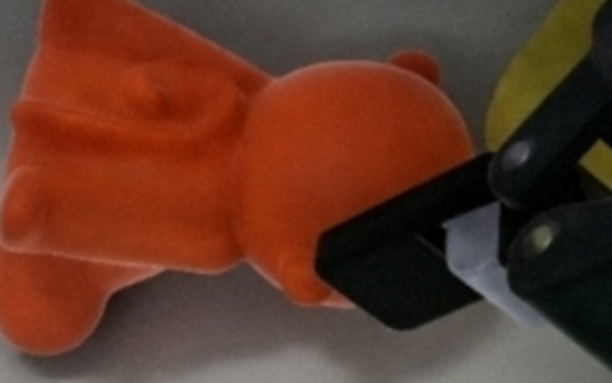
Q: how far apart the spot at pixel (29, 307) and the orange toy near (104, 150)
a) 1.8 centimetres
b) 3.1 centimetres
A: b)
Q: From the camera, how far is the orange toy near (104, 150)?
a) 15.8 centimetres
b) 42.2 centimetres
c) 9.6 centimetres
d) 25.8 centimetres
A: b)
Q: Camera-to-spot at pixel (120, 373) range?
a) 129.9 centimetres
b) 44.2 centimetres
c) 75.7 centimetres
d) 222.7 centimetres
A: b)
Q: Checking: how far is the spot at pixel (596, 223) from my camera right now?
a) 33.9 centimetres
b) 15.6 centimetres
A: a)
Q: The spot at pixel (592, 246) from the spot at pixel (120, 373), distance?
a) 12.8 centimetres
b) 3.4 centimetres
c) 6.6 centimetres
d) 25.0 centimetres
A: a)
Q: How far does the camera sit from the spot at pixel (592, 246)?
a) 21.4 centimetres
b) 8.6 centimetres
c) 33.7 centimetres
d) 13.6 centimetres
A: c)
